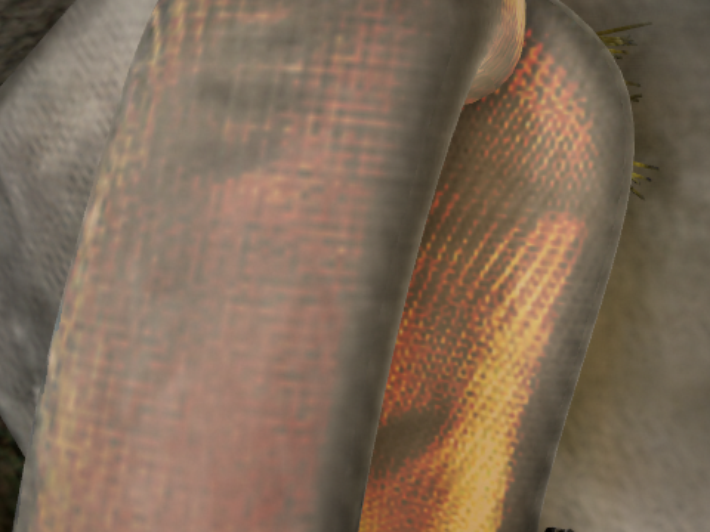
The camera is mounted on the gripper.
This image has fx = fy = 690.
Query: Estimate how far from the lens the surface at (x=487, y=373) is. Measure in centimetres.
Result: 7.8
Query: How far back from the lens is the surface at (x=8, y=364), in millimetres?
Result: 172
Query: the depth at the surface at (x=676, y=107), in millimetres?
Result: 110
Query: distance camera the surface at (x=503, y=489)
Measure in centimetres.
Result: 7.8
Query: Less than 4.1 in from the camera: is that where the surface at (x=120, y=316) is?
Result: Yes.
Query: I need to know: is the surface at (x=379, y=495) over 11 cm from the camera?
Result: No.
